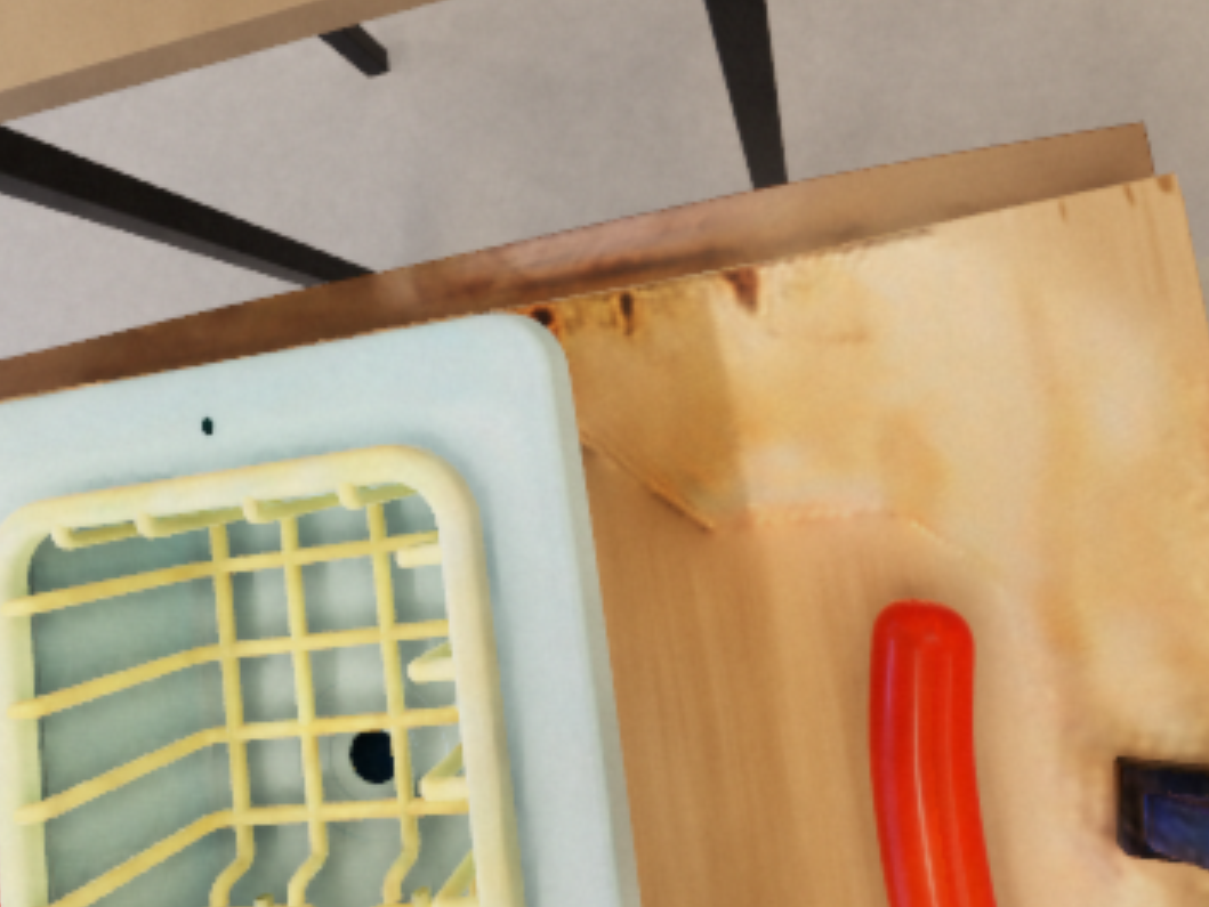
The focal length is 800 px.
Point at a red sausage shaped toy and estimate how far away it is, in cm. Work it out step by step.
Pixel: (940, 881)
Edges: (876, 826), (982, 814)
Size in pixels = sqrt((982 - 876)^2 + (826 - 814)^2) = 107 px
Actual size ≈ 2.8 cm
Depth = focal length * actual size / size in pixels = 800 * 2.8 / 107 = 20.9 cm
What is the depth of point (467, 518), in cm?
17.2
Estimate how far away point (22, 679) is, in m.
0.20
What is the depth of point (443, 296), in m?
0.29
